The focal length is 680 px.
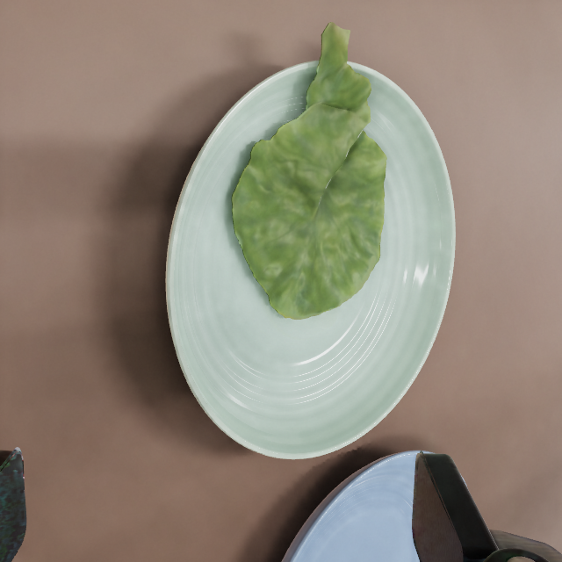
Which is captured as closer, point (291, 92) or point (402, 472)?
point (291, 92)

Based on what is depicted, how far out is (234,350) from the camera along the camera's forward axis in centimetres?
33.6

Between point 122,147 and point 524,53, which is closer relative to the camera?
point 122,147

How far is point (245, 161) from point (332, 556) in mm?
246

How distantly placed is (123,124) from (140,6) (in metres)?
0.049

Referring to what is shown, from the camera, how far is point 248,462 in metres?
0.361

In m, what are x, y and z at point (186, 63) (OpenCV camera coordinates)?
(-0.042, -0.097, 0.301)

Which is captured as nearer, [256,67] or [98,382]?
[98,382]

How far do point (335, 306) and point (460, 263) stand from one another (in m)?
0.130

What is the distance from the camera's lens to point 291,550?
1.182ft

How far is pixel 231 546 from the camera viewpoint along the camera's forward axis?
361 mm

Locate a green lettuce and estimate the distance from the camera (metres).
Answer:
(288, 186), 0.337 metres

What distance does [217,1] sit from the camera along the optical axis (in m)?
0.307

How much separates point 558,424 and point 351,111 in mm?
393

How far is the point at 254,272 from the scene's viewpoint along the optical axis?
33.3cm

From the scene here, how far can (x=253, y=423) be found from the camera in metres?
0.335

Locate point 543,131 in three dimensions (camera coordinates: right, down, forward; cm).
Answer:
(19.7, -11.3, 51.0)

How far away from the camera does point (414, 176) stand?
39.1cm
